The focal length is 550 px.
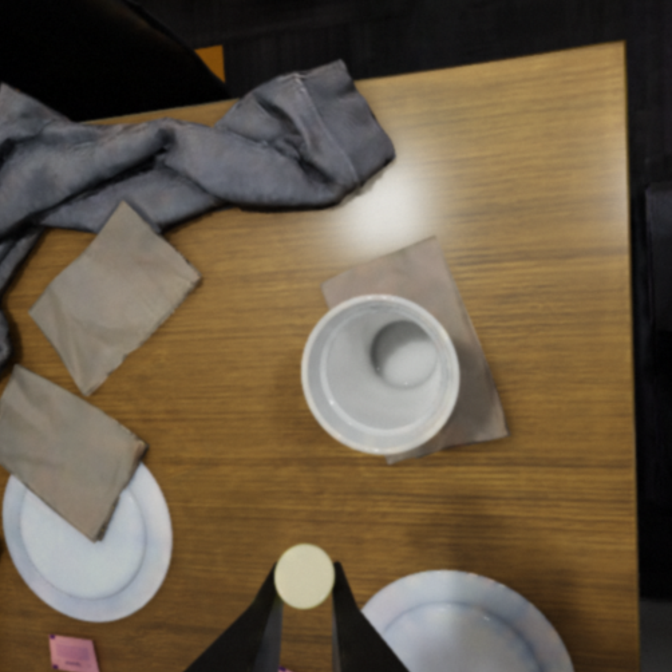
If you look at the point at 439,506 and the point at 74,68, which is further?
the point at 74,68

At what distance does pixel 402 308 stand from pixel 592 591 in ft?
0.97

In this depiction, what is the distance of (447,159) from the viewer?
43.3 cm

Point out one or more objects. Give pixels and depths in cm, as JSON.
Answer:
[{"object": "gray cloth", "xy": [153, 162], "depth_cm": 48.3}, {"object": "cup", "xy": [379, 380], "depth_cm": 43.1}, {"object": "pink packet", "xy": [62, 651], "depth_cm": 54.5}, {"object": "white plate", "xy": [80, 580], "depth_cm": 52.4}, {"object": "brown napkin", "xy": [135, 265], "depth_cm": 49.8}]

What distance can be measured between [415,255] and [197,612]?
384 mm

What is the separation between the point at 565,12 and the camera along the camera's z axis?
3.656ft

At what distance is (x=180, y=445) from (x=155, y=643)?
7.76 inches

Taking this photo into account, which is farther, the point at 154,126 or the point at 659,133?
the point at 659,133

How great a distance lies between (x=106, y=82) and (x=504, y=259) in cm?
57.6

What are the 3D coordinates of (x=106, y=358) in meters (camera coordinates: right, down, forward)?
(-0.215, 0.021, 0.513)

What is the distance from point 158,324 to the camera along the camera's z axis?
0.50 m

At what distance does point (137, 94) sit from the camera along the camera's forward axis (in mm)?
739

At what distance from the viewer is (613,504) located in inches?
16.59

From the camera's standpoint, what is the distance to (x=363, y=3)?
1.20 m

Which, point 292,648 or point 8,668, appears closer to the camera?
point 292,648

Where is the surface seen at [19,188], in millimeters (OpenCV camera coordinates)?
(-273, -128, 473)

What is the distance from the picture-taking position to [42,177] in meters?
0.47

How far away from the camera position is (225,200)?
454 mm
